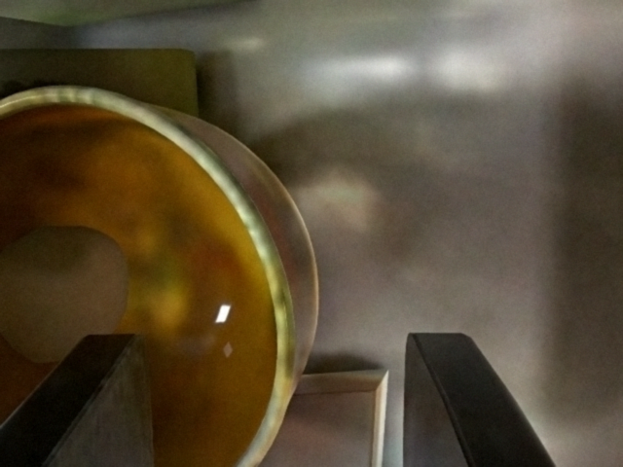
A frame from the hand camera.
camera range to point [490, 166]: 13.0 cm
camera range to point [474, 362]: 6.3 cm
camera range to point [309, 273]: 10.9 cm
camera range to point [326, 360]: 15.0 cm
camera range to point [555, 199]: 12.8 cm
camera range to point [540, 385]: 13.6 cm
